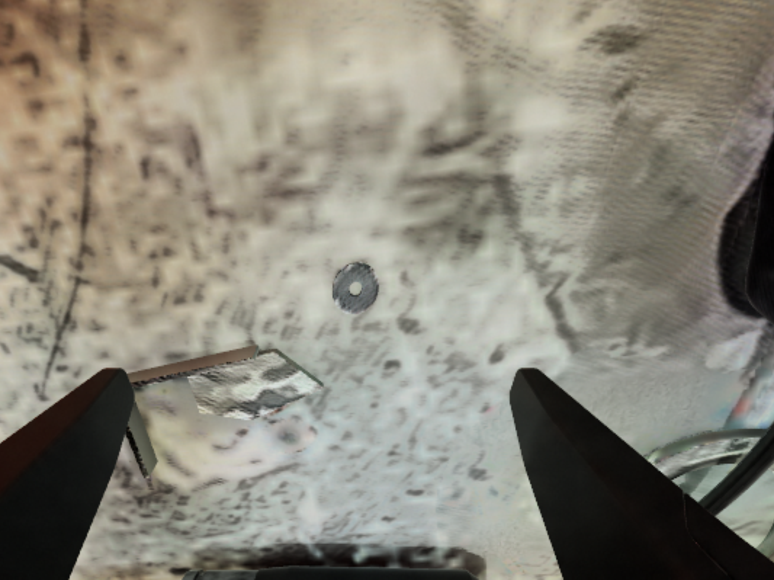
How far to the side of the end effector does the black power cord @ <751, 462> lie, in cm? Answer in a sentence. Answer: Seen from the wrist camera, the black power cord @ <751, 462> is offset from the fingertips by 19 centimetres to the right.
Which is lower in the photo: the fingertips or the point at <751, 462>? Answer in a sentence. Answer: In the photo, the point at <751, 462> appears lower than the fingertips.
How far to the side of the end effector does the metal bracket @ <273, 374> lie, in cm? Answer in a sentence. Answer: Seen from the wrist camera, the metal bracket @ <273, 374> is offset from the fingertips by 3 centimetres to the left.
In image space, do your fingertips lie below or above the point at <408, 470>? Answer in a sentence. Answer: The fingertips appear above the point at <408, 470> in the shot.
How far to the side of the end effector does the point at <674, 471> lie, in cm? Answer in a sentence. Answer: Seen from the wrist camera, the point at <674, 471> is offset from the fingertips by 17 centimetres to the right.
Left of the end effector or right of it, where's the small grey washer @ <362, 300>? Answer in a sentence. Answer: Relative to the gripper, the small grey washer @ <362, 300> is on the right.
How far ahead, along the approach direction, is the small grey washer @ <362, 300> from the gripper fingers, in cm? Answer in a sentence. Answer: In the pointing direction, the distance still to close between the jaws and the small grey washer @ <362, 300> is 8 centimetres.
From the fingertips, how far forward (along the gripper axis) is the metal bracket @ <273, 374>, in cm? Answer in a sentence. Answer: Along the tool axis, the metal bracket @ <273, 374> sits beyond the tool tip by 7 centimetres.
